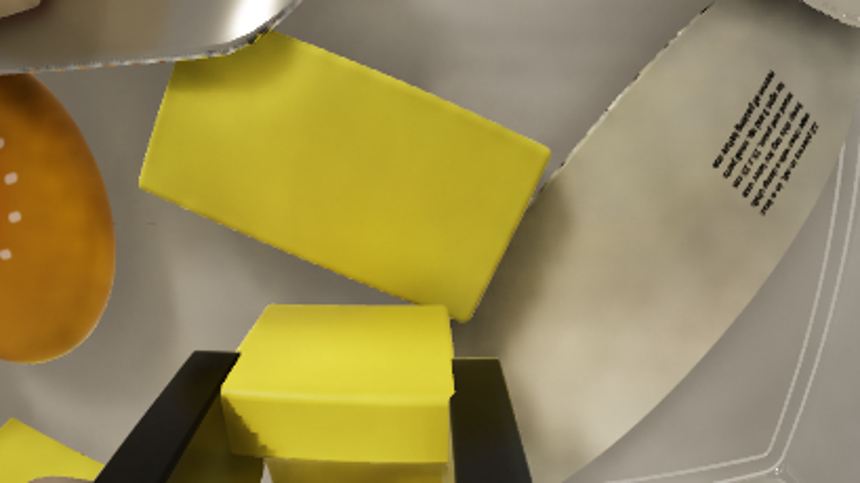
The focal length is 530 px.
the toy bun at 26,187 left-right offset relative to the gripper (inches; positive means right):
-2.4
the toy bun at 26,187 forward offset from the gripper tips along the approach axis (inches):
0.6
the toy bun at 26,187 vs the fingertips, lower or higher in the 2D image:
higher
